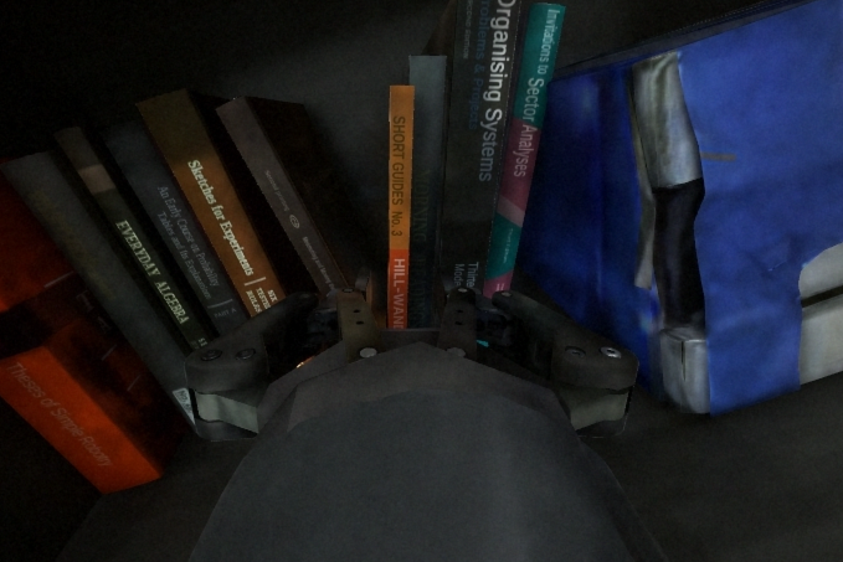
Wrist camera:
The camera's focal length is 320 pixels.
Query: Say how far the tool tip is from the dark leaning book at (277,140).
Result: 0.139 metres.
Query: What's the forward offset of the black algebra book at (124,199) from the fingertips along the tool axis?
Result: 0.026 metres.
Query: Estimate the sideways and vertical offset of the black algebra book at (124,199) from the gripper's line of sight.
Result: 0.180 metres left and 0.047 metres up.
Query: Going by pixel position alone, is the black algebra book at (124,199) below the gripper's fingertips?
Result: No.
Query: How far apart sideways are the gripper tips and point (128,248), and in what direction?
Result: 0.185 metres left.
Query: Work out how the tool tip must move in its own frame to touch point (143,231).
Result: 0.173 metres left, 0.025 metres up and 0.027 metres forward.
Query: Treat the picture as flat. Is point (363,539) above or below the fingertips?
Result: Below.
